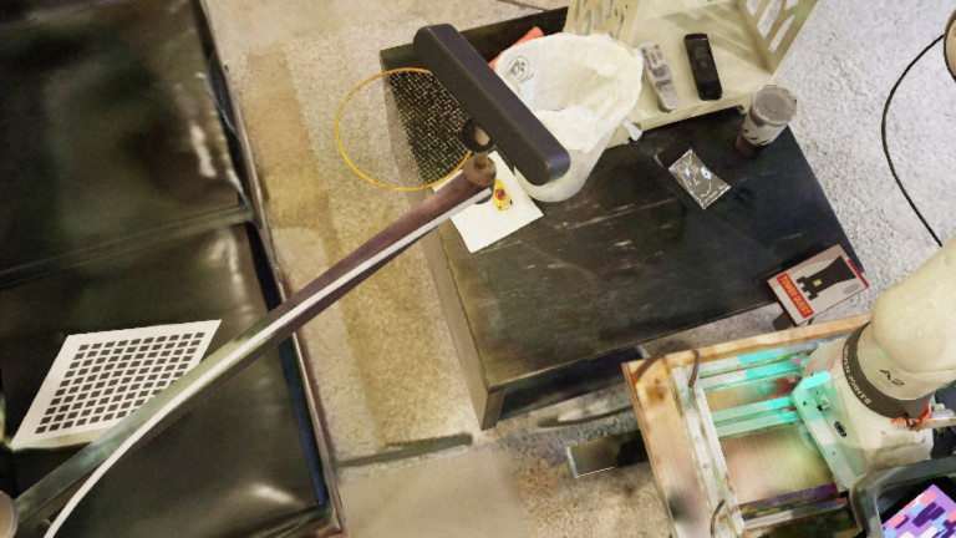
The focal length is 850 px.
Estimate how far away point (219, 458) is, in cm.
154.6
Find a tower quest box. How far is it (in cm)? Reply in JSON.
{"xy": [812, 284], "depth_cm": 168.3}
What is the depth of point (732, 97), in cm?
179.7
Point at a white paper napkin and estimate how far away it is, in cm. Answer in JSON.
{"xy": [477, 223], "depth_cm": 172.0}
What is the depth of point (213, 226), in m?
1.727
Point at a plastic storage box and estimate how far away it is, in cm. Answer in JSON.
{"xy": [878, 490], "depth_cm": 98.3}
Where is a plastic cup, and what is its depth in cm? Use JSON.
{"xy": [774, 108], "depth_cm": 167.0}
